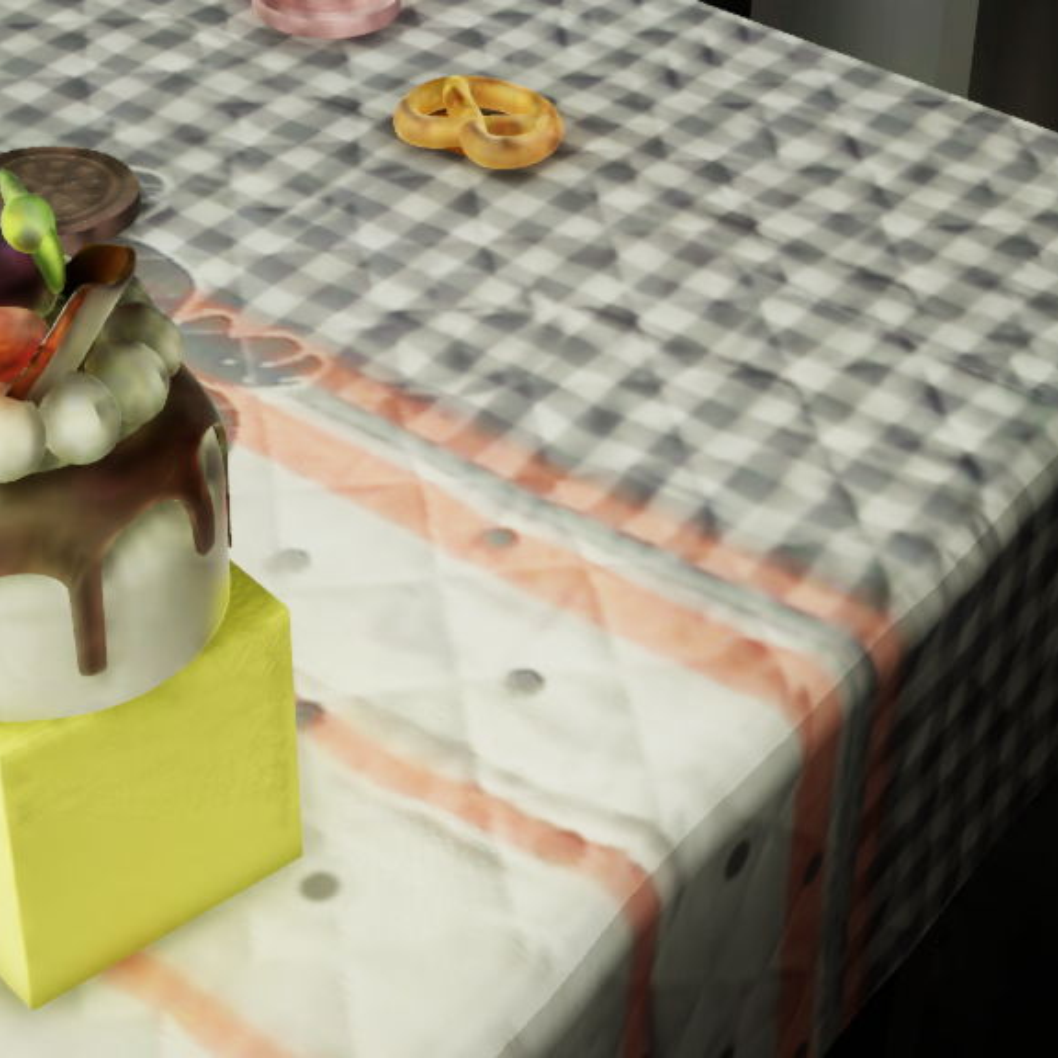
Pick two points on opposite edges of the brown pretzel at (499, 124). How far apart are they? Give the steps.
Physical size ≈ 4.7 cm
Endpoints: (404, 95), (558, 143)
Size in the image = √((558 - 404)² + (143 - 95)²) = 161 px
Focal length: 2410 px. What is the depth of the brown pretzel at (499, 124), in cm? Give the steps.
Depth = focal length · physical size / size in the image = 2410 · 4.7 / 161 = 70.4 cm
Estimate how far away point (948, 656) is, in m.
0.554
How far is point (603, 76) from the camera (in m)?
0.713
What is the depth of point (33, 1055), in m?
0.421
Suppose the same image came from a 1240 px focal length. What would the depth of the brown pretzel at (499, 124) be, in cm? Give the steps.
Depth = focal length · physical size / size in the image = 1240 · 4.7 / 161 = 36.2 cm
